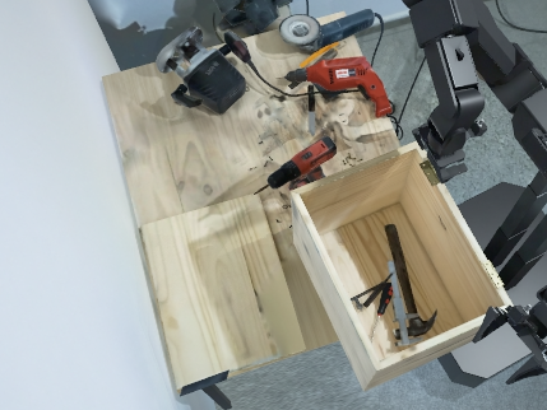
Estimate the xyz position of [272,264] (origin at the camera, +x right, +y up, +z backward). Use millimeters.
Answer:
(-3, -162, -1810)

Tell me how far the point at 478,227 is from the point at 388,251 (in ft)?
2.688

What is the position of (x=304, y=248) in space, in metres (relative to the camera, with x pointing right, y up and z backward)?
(0.078, -0.113, -1.698)

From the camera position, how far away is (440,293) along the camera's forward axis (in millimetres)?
1752

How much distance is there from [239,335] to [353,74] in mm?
849

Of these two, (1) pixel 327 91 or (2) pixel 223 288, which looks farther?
(1) pixel 327 91

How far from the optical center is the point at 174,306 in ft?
5.842

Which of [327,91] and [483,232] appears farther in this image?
[483,232]

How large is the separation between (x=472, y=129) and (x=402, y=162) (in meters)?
0.238

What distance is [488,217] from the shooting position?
2472mm

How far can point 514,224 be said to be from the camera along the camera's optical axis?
1.979m

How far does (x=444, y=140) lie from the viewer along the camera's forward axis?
132.9cm

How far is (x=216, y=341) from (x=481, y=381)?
1074 millimetres

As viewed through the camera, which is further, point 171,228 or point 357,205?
point 171,228

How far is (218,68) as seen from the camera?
1.972 m

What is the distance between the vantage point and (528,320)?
1.178 meters

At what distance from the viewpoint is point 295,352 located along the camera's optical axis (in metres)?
1.707
